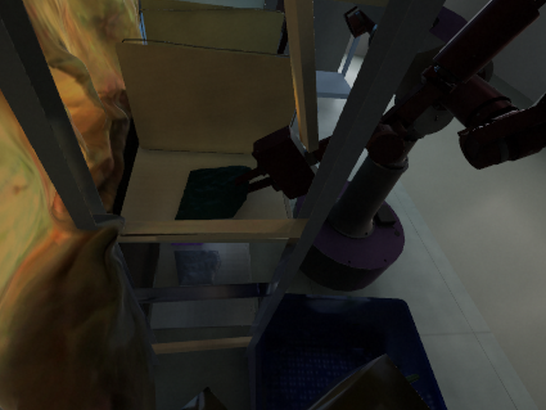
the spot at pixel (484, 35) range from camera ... 387 mm
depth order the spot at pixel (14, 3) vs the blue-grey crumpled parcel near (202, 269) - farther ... The blue-grey crumpled parcel near (202, 269)
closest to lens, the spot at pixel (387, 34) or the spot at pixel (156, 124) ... The spot at pixel (387, 34)
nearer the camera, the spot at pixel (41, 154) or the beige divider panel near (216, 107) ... The spot at pixel (41, 154)
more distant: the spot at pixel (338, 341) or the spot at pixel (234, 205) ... The spot at pixel (338, 341)
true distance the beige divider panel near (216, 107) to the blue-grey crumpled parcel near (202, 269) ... 703 mm
